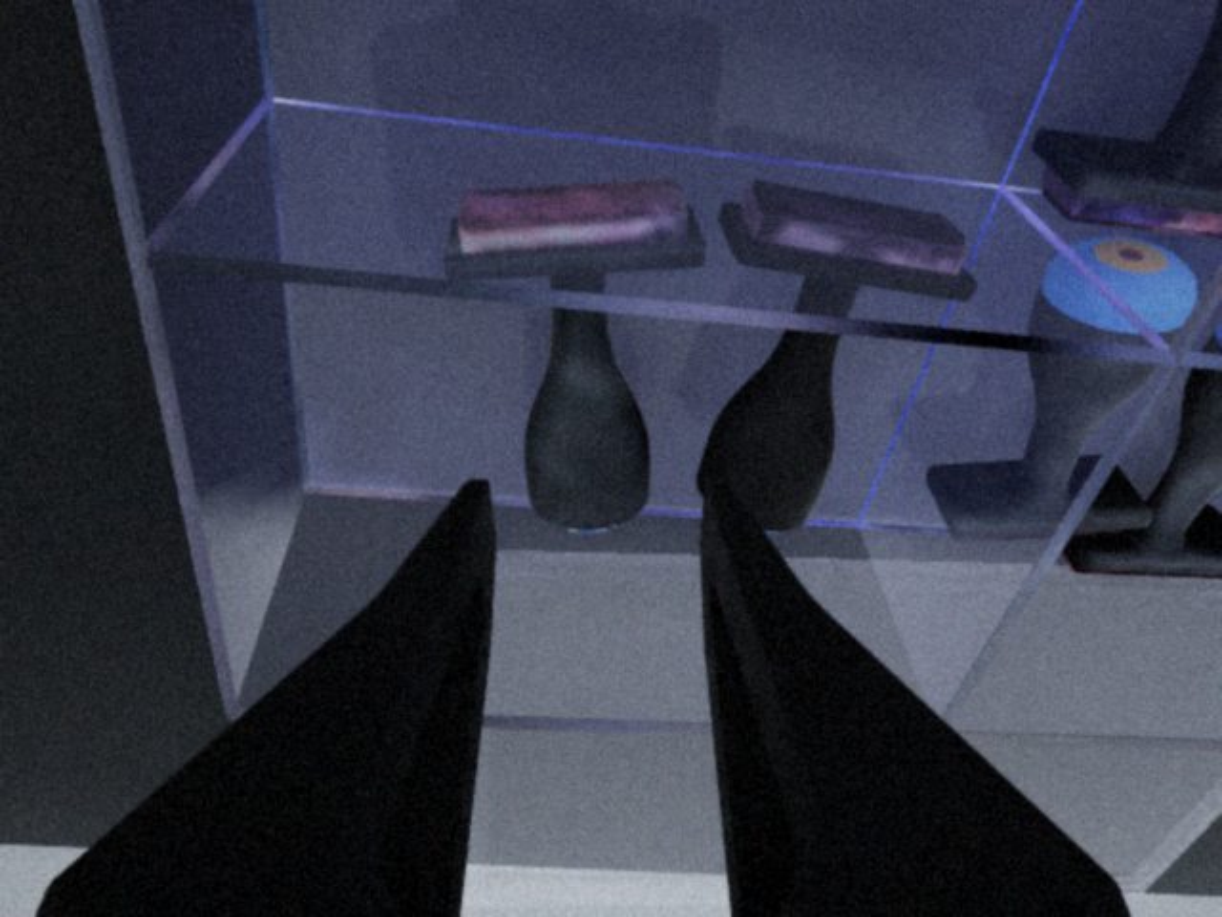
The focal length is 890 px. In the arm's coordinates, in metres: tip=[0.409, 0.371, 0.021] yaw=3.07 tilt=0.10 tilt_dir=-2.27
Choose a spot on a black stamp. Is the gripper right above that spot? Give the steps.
Black stamp: pixel (604, 434)
Going straight down, the gripper lands at: (592, 430)
Offset right in the image ≈ 0.002 m
Offset up in the image ≈ -0.001 m
Image right, in the arm's axes = (cos(yaw), sin(yaw)) = (cos(3.07), sin(3.07)) = (-0.997, 0.072)
Image up, in the arm's axes = (-sin(yaw), cos(yaw)) = (-0.072, -0.997)
Move = offset right * image right + offset up * image up = 0.002 * (-0.997, 0.072) + (-0.001) * (-0.072, -0.997) = (-0.002, 0.001) m
New position = tip + move = (0.409, 0.371) + (-0.002, 0.001) = (0.407, 0.372) m
Length of the move = sqrt((-0.002)^2 + 0.001^2) = 0.002 m
Lined up (within 0.02 m)? 0.002 < 0.02, so yes
